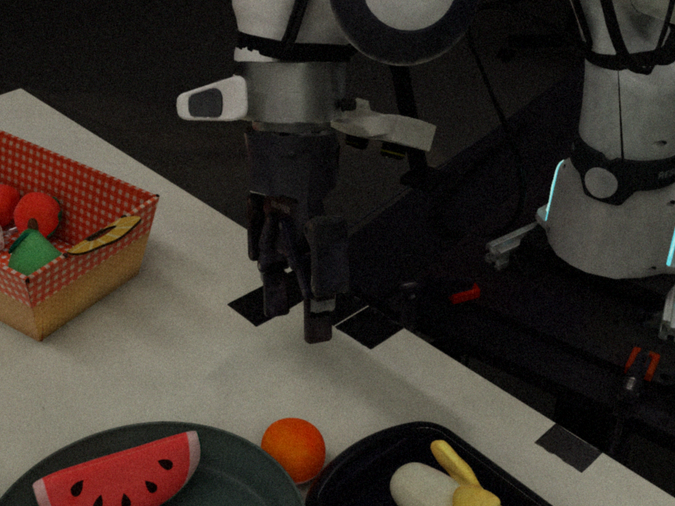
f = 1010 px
- i need the depth for point x=627, y=17
Reply in plain English.
- Looks like 98.1 cm.
- Kindly provide the distance between the red watermelon slice at x=91, y=496 and point x=499, y=236. Reply in plain English.
- Best guess: 62.3 cm.
- I need to know which of the red watermelon slice at x=91, y=496 and point x=456, y=273 is farther from the camera. Reply in plain English.
- Looks like point x=456, y=273.
- Which of point x=433, y=420 and point x=499, y=236 is at the greater distance from the camera? Reply in plain English.
- Point x=499, y=236 is more distant.
- Quick check: how far is point x=456, y=273 from point x=439, y=184? Reply in plain English.
- The distance is about 21.1 cm.
- Guess how far point x=573, y=144 is from the lens. Reply in plain English.
- Looks like 108.0 cm.
- Is point x=439, y=184 more in the foreground than point x=105, y=265?
- nope
- Q: distance between point x=433, y=420 and point x=105, y=265? Reply in plain English.
- 37.1 cm or so.
